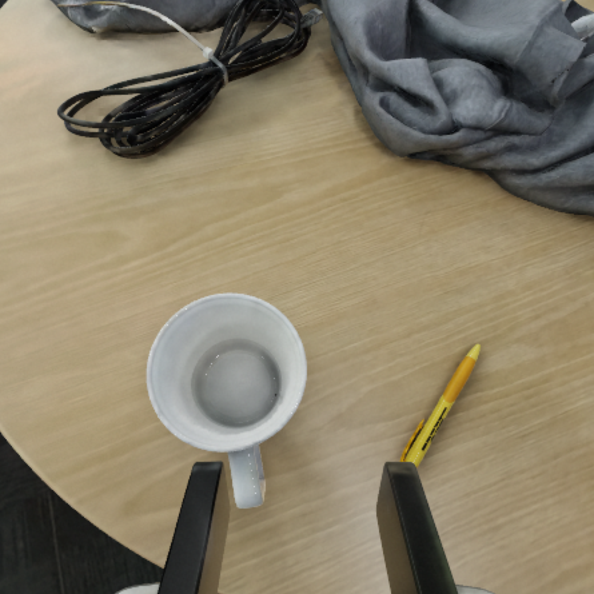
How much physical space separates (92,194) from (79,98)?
89mm

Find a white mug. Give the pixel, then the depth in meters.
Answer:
[219,366], 0.297 meters

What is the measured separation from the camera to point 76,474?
269 mm

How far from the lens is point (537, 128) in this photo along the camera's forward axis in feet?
1.13

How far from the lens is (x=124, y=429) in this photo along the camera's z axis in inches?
11.10

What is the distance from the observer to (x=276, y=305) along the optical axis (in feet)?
1.07

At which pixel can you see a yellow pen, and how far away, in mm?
[427, 431], 286 mm

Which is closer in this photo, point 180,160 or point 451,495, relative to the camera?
point 451,495

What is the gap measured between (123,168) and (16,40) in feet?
0.72

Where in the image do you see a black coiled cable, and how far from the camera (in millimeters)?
(144,120), 338 millimeters

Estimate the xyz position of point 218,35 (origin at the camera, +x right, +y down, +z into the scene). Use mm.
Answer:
(-93, -306, 440)

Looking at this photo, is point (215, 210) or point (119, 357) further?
point (215, 210)

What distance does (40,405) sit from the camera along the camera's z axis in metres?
0.28

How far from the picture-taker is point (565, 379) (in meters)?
0.32

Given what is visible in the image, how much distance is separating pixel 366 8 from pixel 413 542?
44.4 centimetres

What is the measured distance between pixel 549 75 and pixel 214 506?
416 millimetres

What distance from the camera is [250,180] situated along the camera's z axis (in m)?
0.37

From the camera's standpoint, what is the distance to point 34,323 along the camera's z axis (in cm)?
30.6

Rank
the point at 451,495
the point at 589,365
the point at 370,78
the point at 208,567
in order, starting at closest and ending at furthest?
1. the point at 208,567
2. the point at 451,495
3. the point at 589,365
4. the point at 370,78

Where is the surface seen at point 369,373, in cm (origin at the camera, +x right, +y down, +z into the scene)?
(6.1, 6.5, 31.0)
